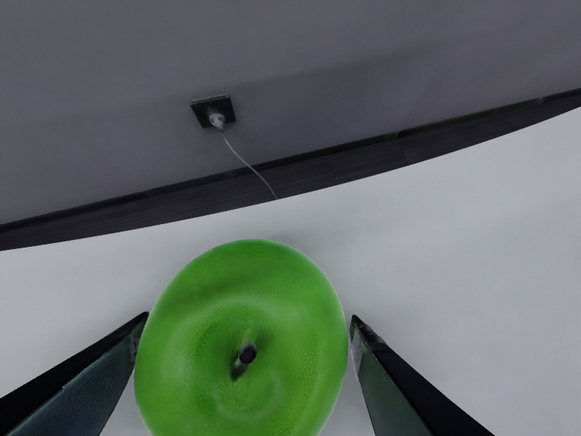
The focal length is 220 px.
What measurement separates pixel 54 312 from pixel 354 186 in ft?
0.645

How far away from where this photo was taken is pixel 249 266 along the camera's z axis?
7.2cm

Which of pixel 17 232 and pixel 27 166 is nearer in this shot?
pixel 27 166

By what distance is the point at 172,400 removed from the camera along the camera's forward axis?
0.062 m

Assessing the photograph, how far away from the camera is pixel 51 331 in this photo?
0.125m

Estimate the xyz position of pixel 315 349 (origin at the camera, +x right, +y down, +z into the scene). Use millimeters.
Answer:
(7, 40, 67)

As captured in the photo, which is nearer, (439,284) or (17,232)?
(439,284)

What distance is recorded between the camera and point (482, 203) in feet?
0.514

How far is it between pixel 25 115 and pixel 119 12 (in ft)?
0.911

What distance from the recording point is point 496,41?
0.549m

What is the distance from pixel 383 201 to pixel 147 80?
46.4cm

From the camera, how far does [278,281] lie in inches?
2.78

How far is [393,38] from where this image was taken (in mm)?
457

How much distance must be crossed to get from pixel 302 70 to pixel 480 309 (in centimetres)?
50.3

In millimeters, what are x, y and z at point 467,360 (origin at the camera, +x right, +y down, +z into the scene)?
(106, 86, 133)

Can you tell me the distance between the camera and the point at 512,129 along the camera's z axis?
967 mm

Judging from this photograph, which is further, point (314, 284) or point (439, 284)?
point (439, 284)
